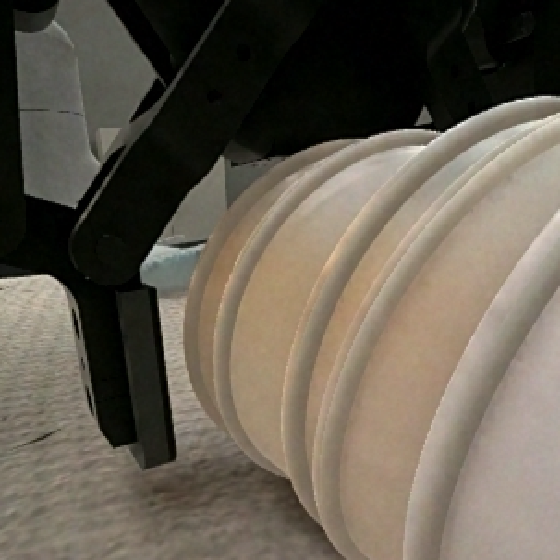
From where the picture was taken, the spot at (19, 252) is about 7.7 cm away.
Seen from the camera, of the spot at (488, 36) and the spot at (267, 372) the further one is the spot at (488, 36).
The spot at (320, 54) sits 10.0 cm from the camera.
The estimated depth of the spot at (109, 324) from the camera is 8.6 cm.
